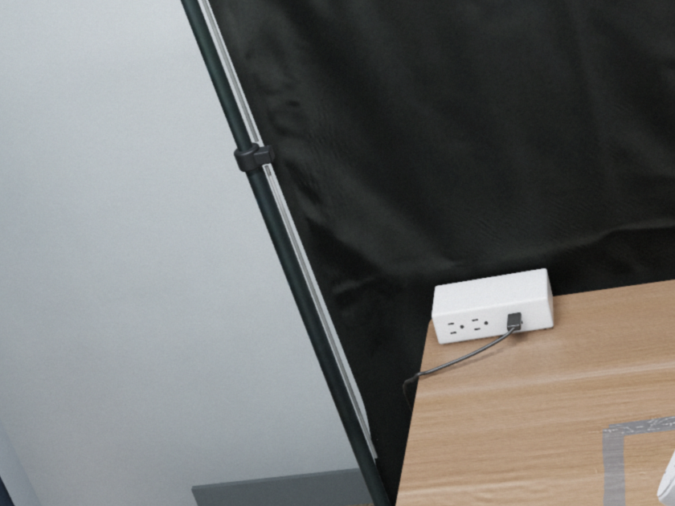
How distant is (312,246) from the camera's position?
151.8 cm

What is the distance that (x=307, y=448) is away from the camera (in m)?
2.728

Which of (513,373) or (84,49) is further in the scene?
(84,49)

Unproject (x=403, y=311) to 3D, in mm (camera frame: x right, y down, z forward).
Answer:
(83, 73, 1598)

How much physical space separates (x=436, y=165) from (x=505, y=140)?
86mm

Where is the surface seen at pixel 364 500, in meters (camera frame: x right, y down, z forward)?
(0.059, 0.538, 2.760)

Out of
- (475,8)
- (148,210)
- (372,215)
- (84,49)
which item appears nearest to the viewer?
(475,8)

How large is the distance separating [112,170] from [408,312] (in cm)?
103.1

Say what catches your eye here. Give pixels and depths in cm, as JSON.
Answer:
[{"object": "white power strip", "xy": [484, 295], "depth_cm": 150.5}]

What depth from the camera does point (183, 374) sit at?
268.0 centimetres

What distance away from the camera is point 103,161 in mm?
2449

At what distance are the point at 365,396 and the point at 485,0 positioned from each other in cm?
54.0

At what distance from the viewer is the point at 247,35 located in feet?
4.565

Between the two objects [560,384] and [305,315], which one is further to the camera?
[305,315]

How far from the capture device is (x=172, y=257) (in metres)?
2.535

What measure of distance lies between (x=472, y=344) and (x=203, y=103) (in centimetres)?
101.4

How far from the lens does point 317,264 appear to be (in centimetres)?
152.9

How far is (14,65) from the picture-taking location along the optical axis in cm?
237.5
